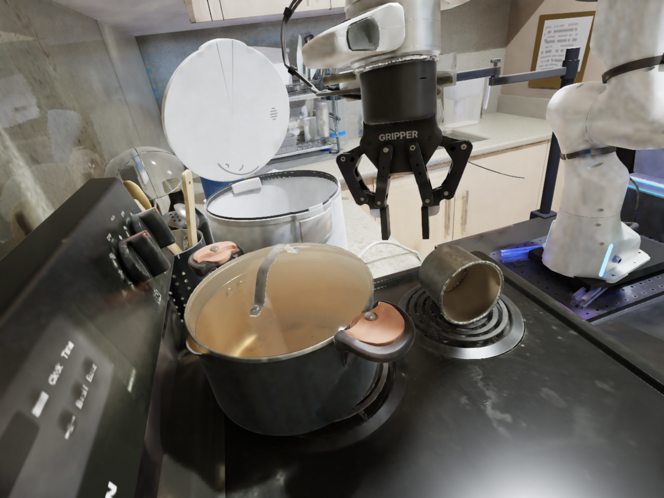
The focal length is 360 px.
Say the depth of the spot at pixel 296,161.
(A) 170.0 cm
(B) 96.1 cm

(A)

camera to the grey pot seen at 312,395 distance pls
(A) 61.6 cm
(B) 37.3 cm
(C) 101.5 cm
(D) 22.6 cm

(B)

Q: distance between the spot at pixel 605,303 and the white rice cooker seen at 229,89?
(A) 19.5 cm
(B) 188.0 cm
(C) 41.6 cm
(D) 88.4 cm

(D)

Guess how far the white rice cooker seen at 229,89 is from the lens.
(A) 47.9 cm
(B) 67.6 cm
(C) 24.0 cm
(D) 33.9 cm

(B)

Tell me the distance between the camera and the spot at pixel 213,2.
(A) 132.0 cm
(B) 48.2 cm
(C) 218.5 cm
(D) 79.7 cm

(A)

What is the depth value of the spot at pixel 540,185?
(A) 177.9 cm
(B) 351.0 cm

(A)

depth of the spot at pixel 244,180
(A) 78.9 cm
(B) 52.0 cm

(A)

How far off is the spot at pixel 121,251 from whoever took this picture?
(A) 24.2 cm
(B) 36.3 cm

(B)

